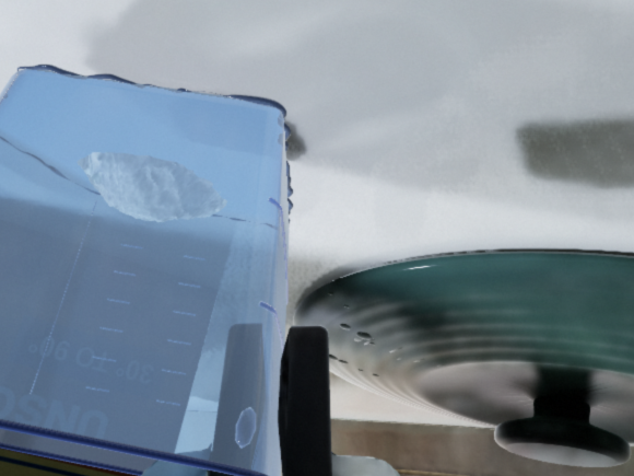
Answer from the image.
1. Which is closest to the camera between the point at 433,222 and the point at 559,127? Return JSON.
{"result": "point at 559,127"}
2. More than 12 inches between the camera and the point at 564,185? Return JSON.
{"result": false}
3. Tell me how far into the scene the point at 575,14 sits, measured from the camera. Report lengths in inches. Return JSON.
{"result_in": 4.4}
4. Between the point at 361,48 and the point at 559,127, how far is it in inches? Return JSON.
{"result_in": 1.8}
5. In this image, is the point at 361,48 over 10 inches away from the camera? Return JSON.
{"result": false}
